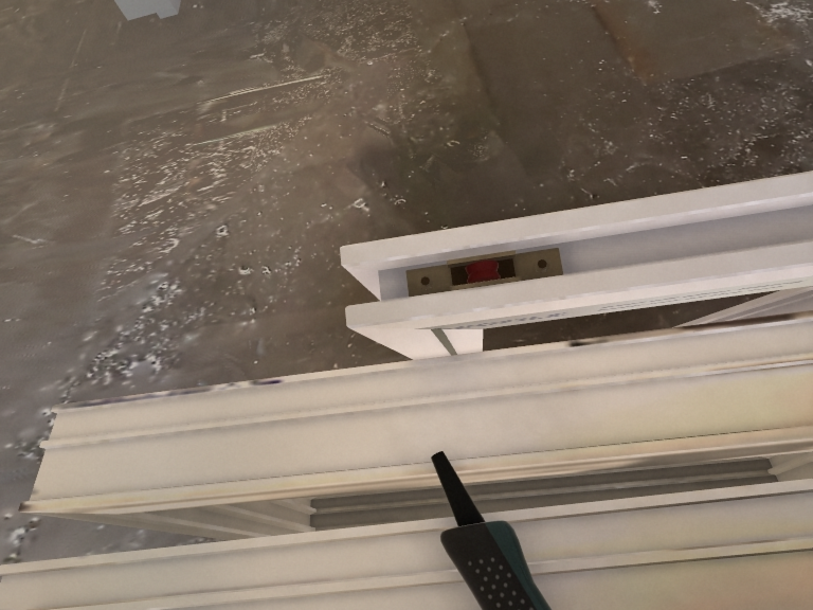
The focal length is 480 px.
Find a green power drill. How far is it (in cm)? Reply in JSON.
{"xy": [473, 537], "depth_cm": 26.6}
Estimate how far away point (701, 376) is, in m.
0.336
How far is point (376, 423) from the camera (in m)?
0.362
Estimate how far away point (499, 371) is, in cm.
36.4
